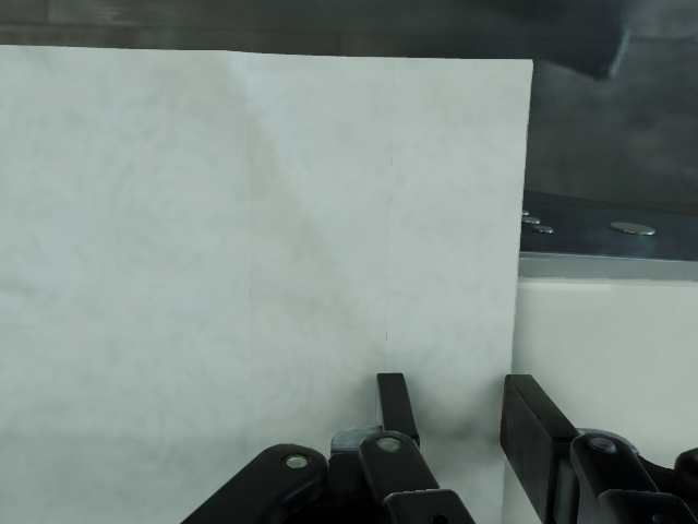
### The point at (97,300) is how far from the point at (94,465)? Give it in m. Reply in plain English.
My estimate is 0.049m.

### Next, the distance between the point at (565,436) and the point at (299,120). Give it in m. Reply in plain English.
About 0.099m, straight-line.

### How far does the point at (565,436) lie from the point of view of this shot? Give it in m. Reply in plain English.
The camera is 0.129m from the point at (565,436).

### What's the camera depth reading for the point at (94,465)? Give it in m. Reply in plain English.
Depth: 0.172m.

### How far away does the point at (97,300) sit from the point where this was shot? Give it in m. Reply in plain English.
It's about 0.165m away.

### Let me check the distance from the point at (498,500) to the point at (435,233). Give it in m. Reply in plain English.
Around 0.078m, point to point.

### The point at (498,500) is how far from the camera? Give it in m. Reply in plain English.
About 0.169m from the camera.

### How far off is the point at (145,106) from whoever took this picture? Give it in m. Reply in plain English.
About 0.157m from the camera.

